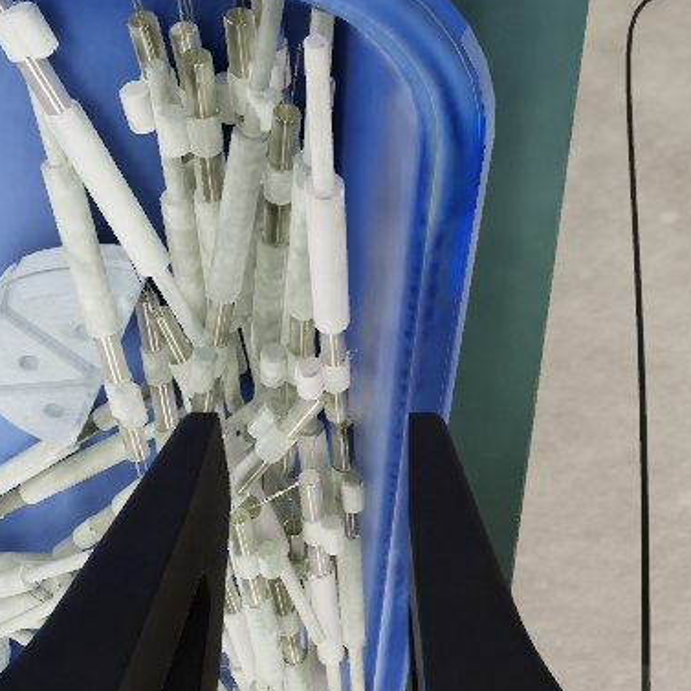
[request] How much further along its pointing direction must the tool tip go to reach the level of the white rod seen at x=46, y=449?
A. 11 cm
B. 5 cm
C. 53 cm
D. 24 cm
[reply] B
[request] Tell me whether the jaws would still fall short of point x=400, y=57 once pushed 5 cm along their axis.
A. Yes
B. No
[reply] B
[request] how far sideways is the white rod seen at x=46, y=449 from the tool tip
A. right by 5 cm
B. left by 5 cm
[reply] B
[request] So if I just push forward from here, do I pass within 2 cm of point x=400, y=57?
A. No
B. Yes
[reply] A
